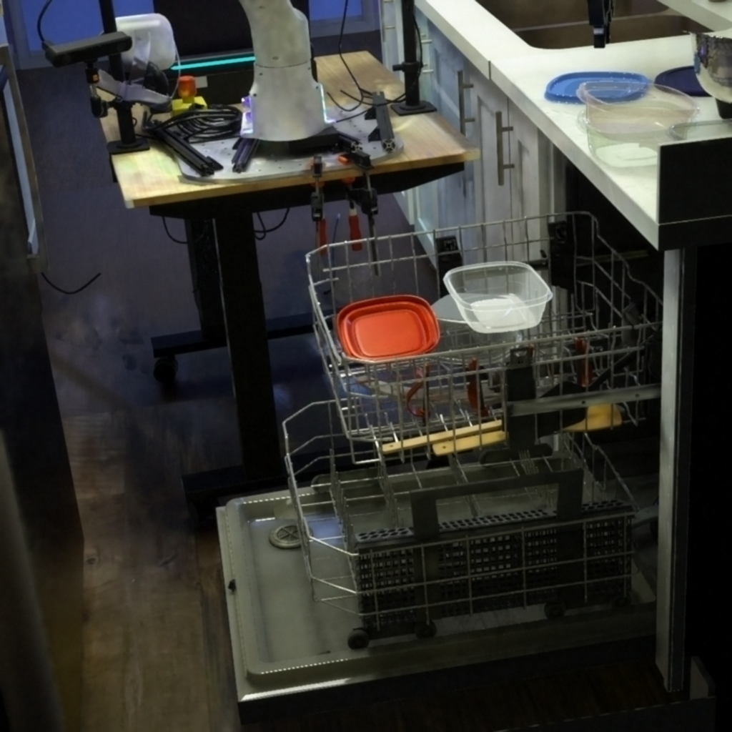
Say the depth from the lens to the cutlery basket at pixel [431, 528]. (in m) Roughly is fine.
About 2.1 m.
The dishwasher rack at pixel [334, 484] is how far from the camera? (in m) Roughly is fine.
About 2.5 m.
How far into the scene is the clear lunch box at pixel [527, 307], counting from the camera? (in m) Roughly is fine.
About 2.2 m.
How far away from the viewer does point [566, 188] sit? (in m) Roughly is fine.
About 2.5 m.
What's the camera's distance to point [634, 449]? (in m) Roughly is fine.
About 2.7 m.
